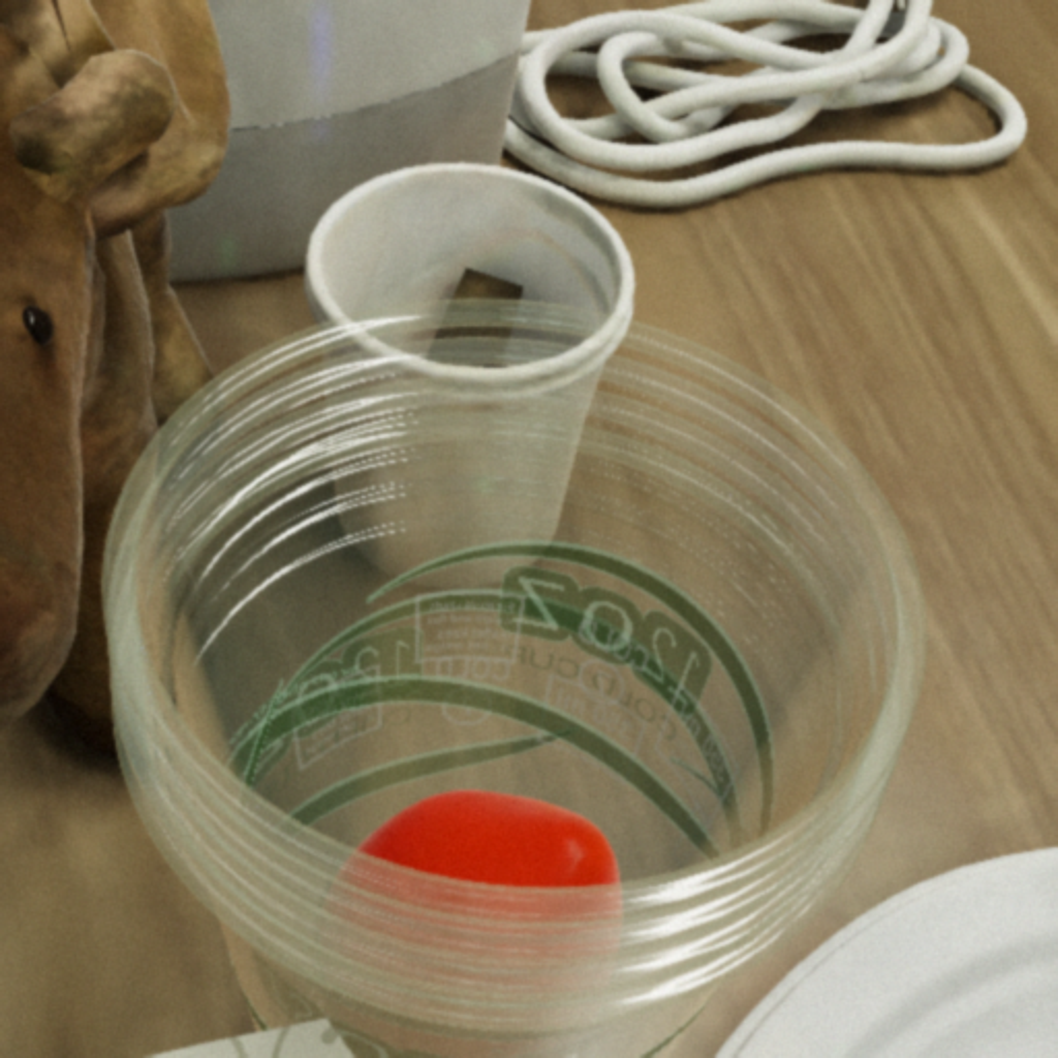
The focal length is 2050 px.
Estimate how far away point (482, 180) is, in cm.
40.3
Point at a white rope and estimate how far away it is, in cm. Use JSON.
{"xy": [862, 56], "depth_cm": 51.7}
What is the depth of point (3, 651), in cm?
21.9
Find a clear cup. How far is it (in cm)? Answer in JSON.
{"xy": [565, 639], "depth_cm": 30.3}
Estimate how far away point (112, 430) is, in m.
0.31
